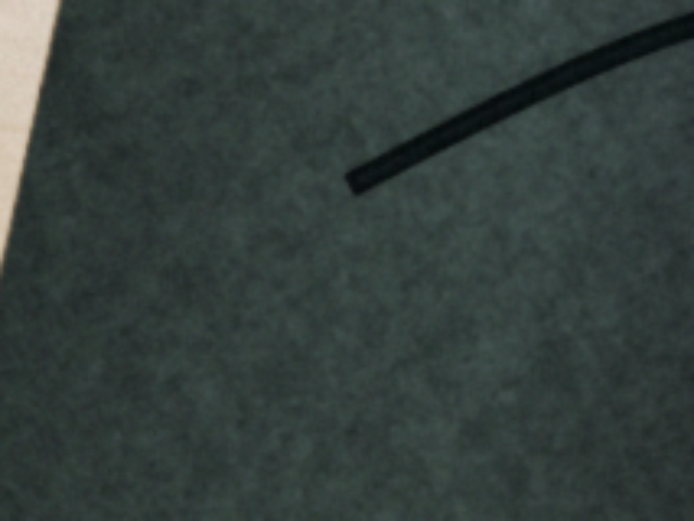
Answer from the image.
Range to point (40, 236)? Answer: 119.2 cm
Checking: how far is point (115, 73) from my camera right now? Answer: 118.9 cm
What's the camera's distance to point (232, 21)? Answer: 119.1 cm
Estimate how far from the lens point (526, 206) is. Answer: 121.1 cm
